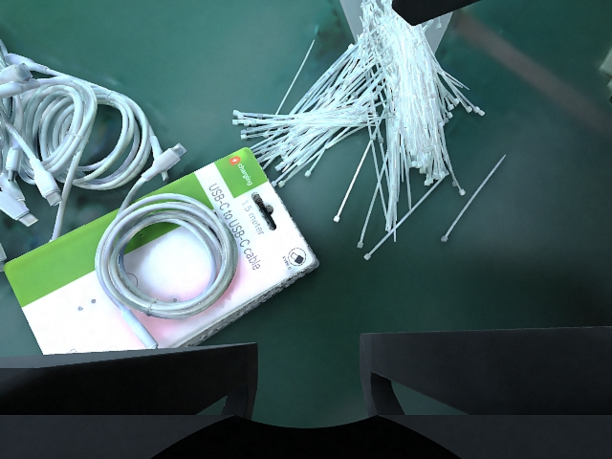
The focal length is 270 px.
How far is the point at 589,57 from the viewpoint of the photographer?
0.272 metres

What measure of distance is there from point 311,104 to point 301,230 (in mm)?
111

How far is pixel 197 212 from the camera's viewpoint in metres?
0.177

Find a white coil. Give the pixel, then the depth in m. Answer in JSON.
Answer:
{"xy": [131, 225], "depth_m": 0.171}

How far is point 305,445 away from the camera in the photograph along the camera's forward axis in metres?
0.014

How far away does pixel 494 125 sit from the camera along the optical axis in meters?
0.250

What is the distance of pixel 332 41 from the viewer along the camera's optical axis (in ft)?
0.806

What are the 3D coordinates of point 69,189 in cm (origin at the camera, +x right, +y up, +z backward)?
(-16.4, 2.8, -18.4)

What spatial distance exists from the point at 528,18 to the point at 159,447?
0.416 meters

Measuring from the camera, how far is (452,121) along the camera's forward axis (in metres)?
0.246

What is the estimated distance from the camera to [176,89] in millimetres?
225

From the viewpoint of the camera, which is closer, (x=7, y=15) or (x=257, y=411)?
(x=257, y=411)

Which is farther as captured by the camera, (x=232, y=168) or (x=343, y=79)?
(x=343, y=79)

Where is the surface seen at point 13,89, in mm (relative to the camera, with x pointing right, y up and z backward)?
(-185, 89, -168)

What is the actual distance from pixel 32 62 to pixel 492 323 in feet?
1.407

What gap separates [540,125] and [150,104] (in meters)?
0.357

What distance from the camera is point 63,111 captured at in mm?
209
